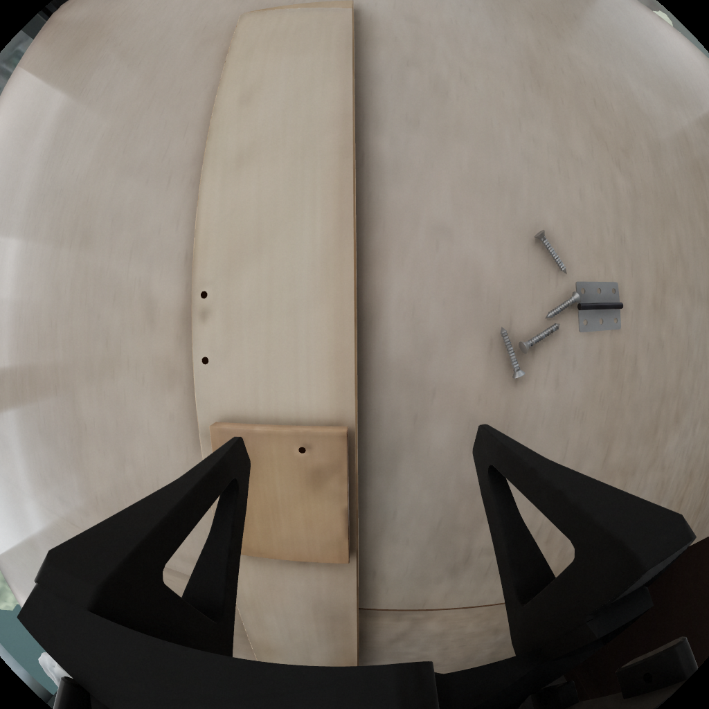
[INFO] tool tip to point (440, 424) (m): 0.07
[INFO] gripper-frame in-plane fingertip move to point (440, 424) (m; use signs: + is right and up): [0.04, -0.03]
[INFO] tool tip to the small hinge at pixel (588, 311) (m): 0.16
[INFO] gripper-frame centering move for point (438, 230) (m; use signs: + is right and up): [0.04, 0.06]
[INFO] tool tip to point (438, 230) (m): 0.11
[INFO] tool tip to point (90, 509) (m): 0.24
